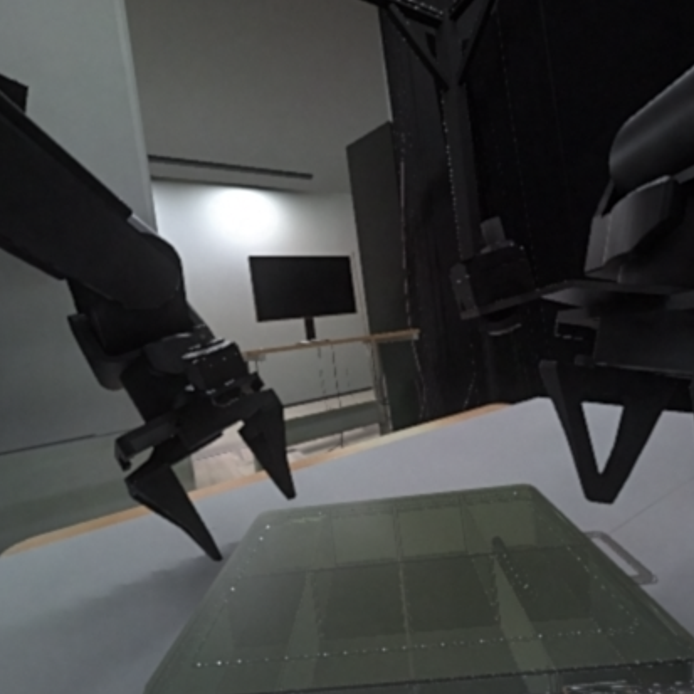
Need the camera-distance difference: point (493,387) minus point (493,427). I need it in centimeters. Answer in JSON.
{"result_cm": 98.0}

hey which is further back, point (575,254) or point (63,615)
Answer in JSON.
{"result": "point (575,254)"}

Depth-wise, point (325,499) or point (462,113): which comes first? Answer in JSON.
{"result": "point (325,499)"}

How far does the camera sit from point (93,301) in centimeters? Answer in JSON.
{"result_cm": 21.8}

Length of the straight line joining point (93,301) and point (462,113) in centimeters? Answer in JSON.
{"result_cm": 172.3}

